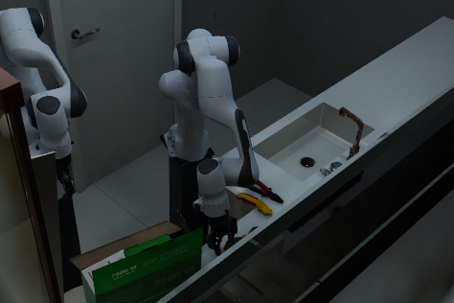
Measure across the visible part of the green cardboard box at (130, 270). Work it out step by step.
True span: about 42.2 cm
Edges: (84, 294), (202, 235)
Apparent span = sqrt((202 - 84)^2 + (294 - 235)^2) = 132 px
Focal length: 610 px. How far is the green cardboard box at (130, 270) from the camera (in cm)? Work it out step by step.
Depth = focal length * true span / apparent span = 610 * 42.2 / 132 = 195.0 cm
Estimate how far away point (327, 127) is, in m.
2.879
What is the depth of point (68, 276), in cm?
267.8
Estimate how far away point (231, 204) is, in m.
2.432
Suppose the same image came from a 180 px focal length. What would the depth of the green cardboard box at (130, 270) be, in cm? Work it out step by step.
Depth = focal length * true span / apparent span = 180 * 42.2 / 132 = 57.5 cm
